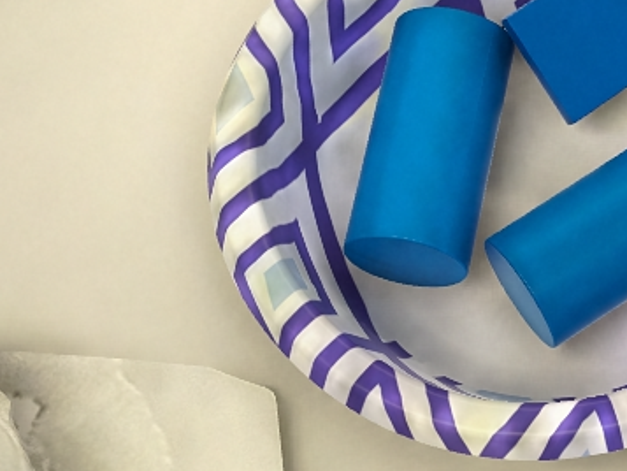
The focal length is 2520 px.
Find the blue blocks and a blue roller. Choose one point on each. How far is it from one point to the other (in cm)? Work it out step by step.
Blue blocks: at (580, 53), depth ≈ 59.9 cm
Blue roller: at (432, 94), depth ≈ 58.7 cm
Difference across the image ≈ 3.6 cm
Depth difference = 59.9 − 58.7 = 1.2 cm
Straight-line distance = √(difference across the image² + depth difference²) = √(3.6² + 1.2²) = 3.8 cm
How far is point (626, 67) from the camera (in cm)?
60.3
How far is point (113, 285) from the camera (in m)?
0.60
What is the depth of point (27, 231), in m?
0.61
